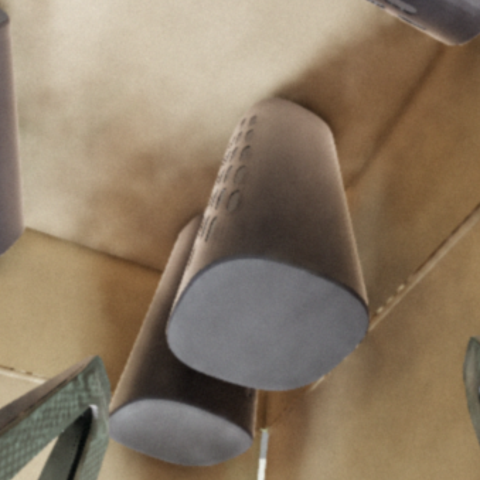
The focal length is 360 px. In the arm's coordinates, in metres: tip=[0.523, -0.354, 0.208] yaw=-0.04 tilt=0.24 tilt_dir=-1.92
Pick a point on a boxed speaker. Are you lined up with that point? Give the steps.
Boxed speaker: pixel (300, 313)
Where the gripper would land: (290, 85)
Error right in the image ≈ 0.006 m
Error up in the image ≈ -0.045 m
Image right, in the arm's axes = (cos(yaw), sin(yaw)) = (cos(-0.04), sin(-0.04)) = (0.999, -0.040)
Image up, in the arm's axes = (-sin(yaw), cos(yaw)) = (0.040, 0.999)
Move = error right × image right + error up × image up = 0.006 × (0.999, -0.040) + (-0.045) × (0.040, 0.999) = (0.004, -0.045) m
New position = tip + move = (0.523, -0.354) + (0.004, -0.045) = (0.527, -0.399) m
Length of the move = √(0.004² + (-0.045)²) = 0.045 m
Lined up (within 0.02 m)? 0.045 ≥ 0.02, so no
